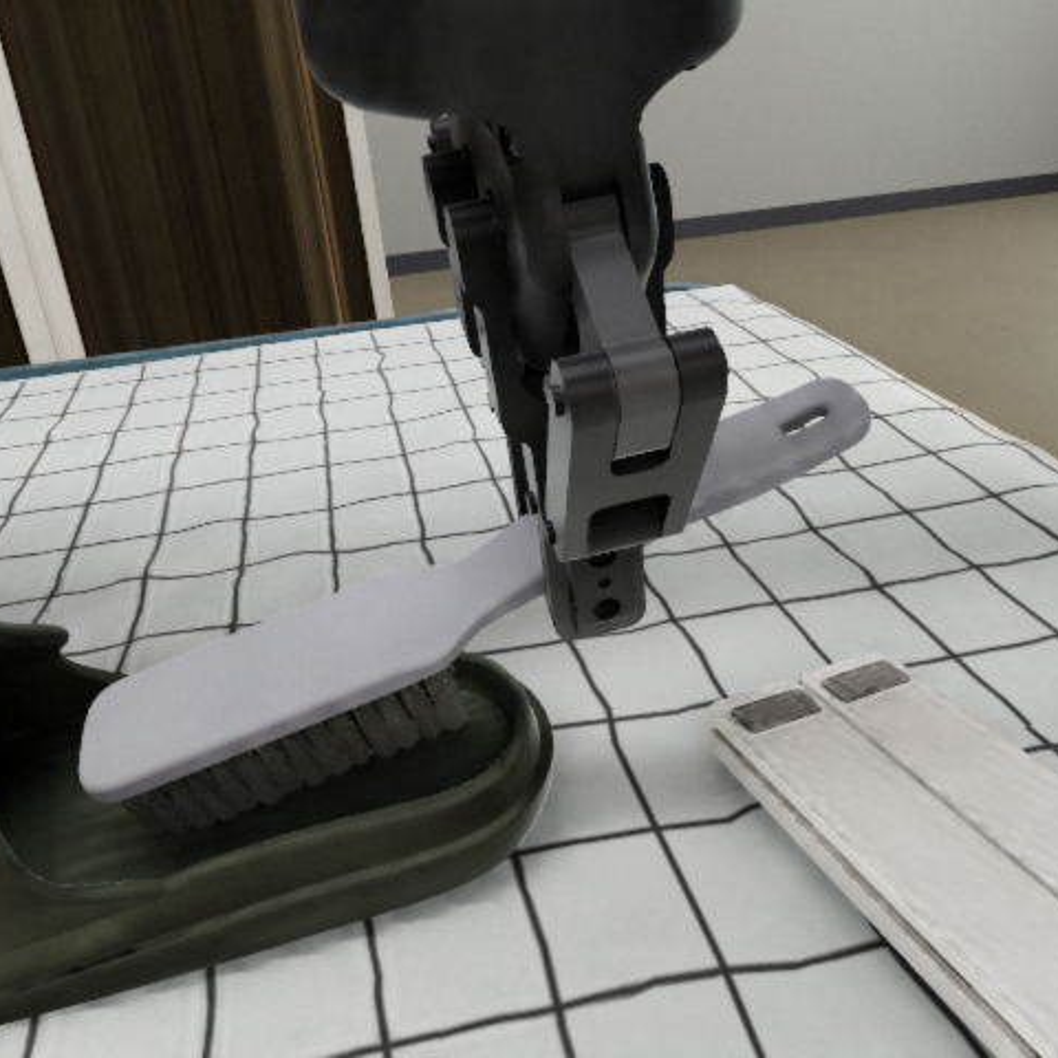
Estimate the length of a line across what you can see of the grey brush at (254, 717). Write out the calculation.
Physical size ≈ 10.5 cm
Opposite edges: (84, 787), (495, 620)
Size in the image = sqrt((495 - 84)^2 + (787 - 620)^2) = 444 px
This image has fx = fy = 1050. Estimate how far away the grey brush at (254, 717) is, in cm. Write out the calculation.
Depth = focal length * physical size / size in the image = 1050 * 10.5 / 444 = 24.8 cm
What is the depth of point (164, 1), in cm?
90.0
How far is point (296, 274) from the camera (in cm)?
105.2
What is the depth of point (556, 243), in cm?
16.1
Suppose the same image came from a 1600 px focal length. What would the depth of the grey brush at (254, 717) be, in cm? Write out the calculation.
Depth = focal length * physical size / size in the image = 1600 * 10.5 / 444 = 37.8 cm
